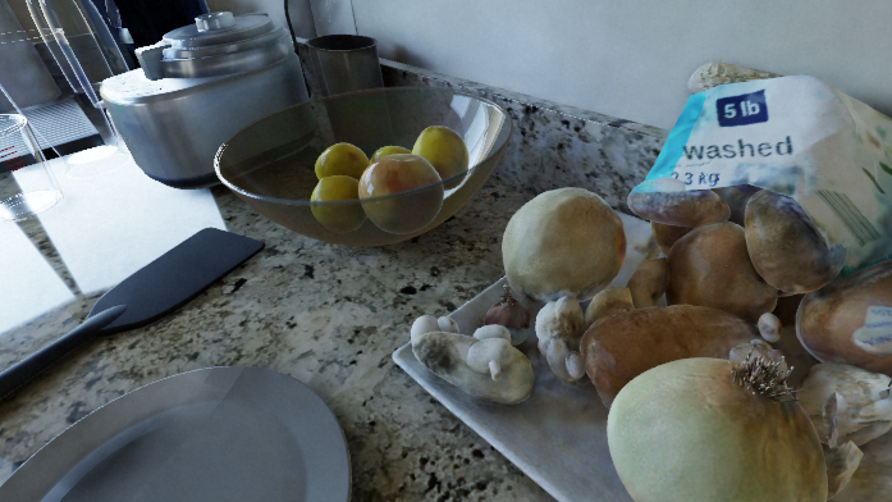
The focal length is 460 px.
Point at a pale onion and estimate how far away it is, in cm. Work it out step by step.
Pixel: (541, 269)
Edges: (503, 251), (627, 239)
Span in pixels = √((627 - 503)² + (251 - 239)²) = 125 px
Physical span ≈ 8.8 cm
Depth = focal length · physical span / span in pixels = 460 · 8.8 / 125 = 32.4 cm
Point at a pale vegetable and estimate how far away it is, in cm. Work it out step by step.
Pixel: (469, 364)
Edges: (412, 346), (532, 370)
Span in pixels = √((532 - 412)² + (370 - 346)²) = 122 px
Physical span ≈ 7.9 cm
Depth = focal length · physical span / span in pixels = 460 · 7.9 / 122 = 29.8 cm
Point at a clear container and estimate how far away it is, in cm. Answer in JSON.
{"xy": [63, 115], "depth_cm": 62.1}
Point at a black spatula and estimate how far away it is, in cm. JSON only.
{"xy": [190, 261], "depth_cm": 47.6}
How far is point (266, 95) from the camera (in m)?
0.595
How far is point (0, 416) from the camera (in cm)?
34.1
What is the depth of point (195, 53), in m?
0.554
